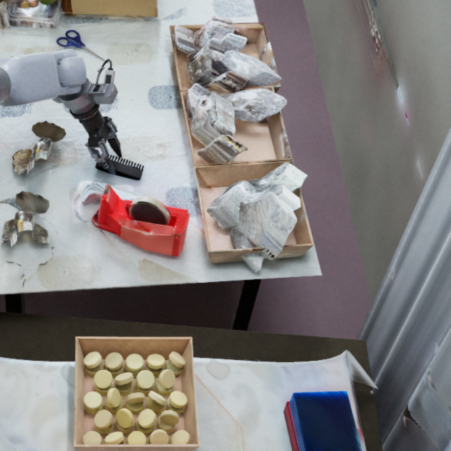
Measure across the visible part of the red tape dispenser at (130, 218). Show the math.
True size ≈ 20.4 cm
Edges: (98, 208), (185, 236)
Size in pixels = √((185 − 98)² + (236 − 208)²) = 91 px
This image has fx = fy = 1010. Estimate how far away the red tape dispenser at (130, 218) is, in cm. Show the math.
Depth = focal length × true size ÷ size in pixels = 1010 × 20.4 ÷ 91 = 226.4 cm
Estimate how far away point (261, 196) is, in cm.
218.3
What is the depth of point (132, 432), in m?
1.904
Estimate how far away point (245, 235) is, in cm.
222.0
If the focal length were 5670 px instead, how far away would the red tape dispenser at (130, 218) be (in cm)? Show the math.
Depth = focal length × true size ÷ size in pixels = 5670 × 20.4 ÷ 91 = 1271.1 cm
